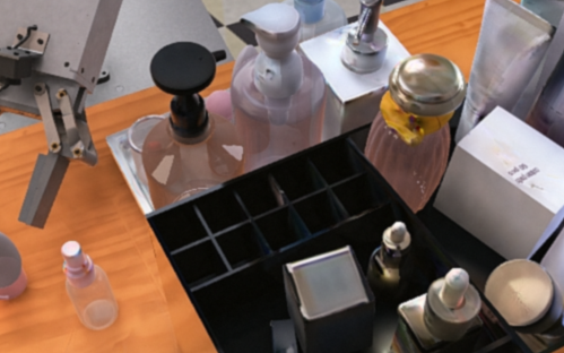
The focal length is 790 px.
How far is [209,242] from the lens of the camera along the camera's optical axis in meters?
0.480

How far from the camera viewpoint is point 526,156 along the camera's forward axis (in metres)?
0.484

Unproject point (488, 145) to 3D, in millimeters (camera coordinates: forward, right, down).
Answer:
(487, 127, -19)

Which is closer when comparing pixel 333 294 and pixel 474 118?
pixel 333 294

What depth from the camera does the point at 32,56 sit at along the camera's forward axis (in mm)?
602

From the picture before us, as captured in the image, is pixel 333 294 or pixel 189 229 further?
pixel 189 229

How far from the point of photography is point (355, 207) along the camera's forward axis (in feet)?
1.760

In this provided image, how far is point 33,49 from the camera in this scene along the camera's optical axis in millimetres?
619

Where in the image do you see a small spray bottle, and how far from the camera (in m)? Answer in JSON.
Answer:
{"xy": [100, 294], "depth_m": 0.603}

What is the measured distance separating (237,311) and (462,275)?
0.533ft

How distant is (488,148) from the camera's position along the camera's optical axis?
0.486 metres

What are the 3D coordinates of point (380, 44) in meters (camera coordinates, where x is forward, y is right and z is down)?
(0.608, 0.075, -0.101)

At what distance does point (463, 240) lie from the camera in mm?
528

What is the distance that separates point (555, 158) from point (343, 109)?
0.586ft

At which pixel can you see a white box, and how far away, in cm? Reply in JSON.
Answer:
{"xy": [517, 198], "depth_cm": 47.7}

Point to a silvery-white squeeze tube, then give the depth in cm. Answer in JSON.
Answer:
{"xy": [520, 58], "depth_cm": 48.8}

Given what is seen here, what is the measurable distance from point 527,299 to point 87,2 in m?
0.403

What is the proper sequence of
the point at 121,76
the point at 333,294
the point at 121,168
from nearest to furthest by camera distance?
the point at 333,294
the point at 121,168
the point at 121,76

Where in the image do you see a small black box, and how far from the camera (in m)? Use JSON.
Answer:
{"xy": [337, 308], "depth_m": 0.436}

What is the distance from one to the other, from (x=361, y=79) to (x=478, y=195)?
15.8cm

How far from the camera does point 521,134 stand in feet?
1.620
